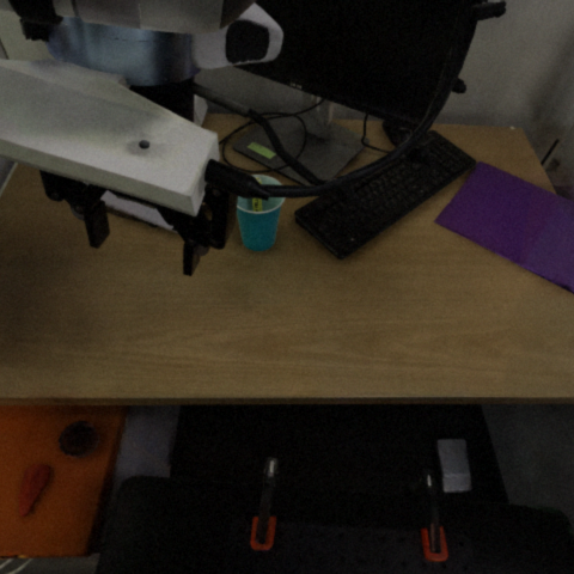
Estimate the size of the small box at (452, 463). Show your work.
Real size ≈ 15.1 cm
Opposite edges: (449, 439), (456, 492)
Apparent size = √((456 - 449)² + (492 - 439)²) = 53 px
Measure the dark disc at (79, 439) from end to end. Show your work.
Real size ≈ 6.7 cm
Opposite edges: (66, 427), (92, 452)
Apparent size = √((92 - 66)² + (452 - 427)²) = 36 px
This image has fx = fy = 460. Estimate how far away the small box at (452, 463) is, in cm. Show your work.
Depth = focal length · real size / apparent size = 460 · 15.1 / 53 = 131.1 cm
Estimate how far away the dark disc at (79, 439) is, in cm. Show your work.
Depth = focal length · real size / apparent size = 460 · 6.7 / 36 = 85.6 cm
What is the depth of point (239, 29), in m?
0.259
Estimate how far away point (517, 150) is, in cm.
110.5
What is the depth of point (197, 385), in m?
0.694
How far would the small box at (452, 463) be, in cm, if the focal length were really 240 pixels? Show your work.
Depth = focal length · real size / apparent size = 240 · 15.1 / 53 = 68.4 cm
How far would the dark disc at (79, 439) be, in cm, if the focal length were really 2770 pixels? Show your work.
Depth = focal length · real size / apparent size = 2770 · 6.7 / 36 = 515.5 cm
